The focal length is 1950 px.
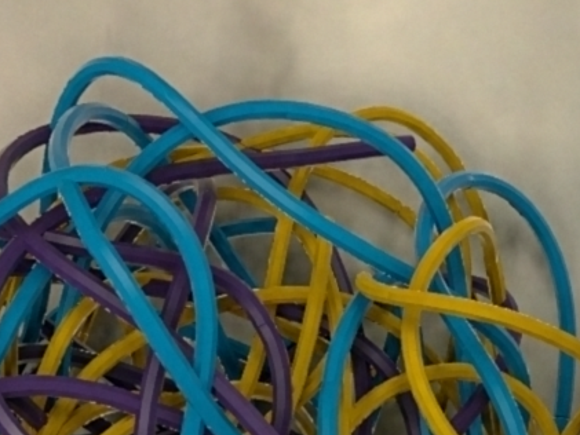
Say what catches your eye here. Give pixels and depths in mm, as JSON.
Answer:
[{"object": "purple cable", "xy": [22, 406], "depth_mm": 177}]

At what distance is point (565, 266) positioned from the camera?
22.1 centimetres

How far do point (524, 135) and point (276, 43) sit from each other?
0.102 feet

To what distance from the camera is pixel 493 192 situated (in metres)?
0.215

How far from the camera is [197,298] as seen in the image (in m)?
0.172

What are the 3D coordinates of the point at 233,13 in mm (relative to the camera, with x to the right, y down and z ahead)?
(-7, -24, 230)

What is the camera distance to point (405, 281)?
18.5 centimetres

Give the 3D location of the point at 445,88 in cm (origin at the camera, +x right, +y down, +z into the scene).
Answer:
(1.8, -1.5, 22.8)

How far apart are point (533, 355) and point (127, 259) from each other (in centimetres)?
6.0

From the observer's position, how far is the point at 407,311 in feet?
0.582

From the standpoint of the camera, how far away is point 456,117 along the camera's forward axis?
0.745ft

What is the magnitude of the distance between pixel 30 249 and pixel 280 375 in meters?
0.027

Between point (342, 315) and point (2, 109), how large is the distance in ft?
0.201

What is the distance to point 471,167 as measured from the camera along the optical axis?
0.226 meters

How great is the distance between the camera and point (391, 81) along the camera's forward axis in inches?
8.98
